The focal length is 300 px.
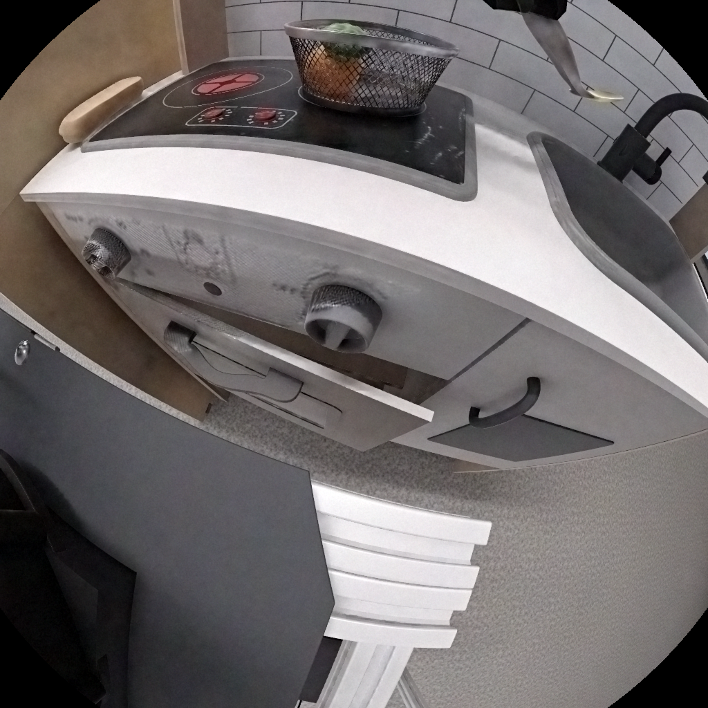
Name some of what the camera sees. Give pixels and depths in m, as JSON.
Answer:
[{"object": "silver mesh basket", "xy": [377, 100], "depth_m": 0.146}, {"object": "tan bread roll", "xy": [135, 93], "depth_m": 0.143}, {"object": "oven door", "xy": [249, 368], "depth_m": 0.267}, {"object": "grey stove knob", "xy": [330, 308], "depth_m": 0.139}]

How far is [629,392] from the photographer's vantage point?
0.139 m

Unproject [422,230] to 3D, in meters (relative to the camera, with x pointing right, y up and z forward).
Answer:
(0.026, 0.047, 0.107)

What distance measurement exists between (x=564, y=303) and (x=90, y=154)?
0.297 m

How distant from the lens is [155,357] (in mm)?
416

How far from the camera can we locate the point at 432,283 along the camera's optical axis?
0.123 meters

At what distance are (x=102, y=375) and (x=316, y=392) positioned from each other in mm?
871

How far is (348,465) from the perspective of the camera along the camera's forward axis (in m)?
0.709

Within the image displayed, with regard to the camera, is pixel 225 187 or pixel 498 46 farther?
pixel 498 46

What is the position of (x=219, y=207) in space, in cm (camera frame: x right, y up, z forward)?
(-5.4, 5.9, 10.3)

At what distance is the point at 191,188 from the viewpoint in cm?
10.5

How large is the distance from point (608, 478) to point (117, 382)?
5.522 feet

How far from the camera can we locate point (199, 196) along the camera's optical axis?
0.103m

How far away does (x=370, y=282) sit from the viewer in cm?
13.5

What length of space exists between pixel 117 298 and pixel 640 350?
0.452 m

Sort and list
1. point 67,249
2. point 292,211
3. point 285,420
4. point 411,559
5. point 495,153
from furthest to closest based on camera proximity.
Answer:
point 285,420, point 67,249, point 495,153, point 292,211, point 411,559

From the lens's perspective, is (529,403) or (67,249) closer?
(529,403)

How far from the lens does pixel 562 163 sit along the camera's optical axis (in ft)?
0.647
